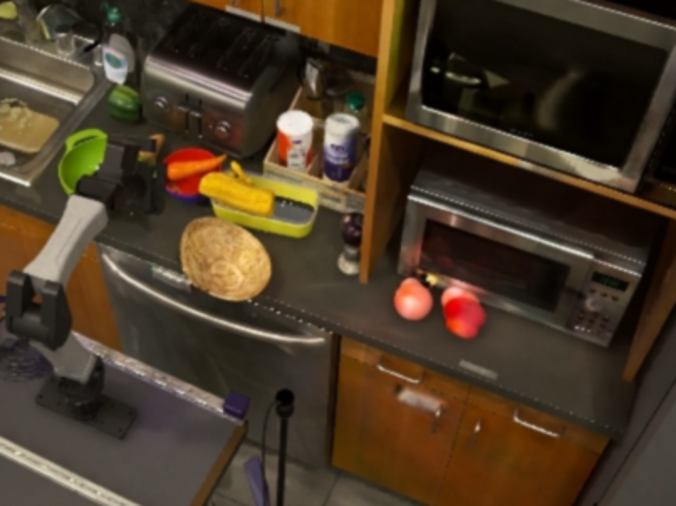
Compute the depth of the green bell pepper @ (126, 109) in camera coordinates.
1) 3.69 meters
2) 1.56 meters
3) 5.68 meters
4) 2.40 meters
4)

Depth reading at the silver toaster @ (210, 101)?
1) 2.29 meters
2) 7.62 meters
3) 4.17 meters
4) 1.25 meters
1)

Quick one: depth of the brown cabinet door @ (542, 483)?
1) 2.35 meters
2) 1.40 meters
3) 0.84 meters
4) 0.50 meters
1)

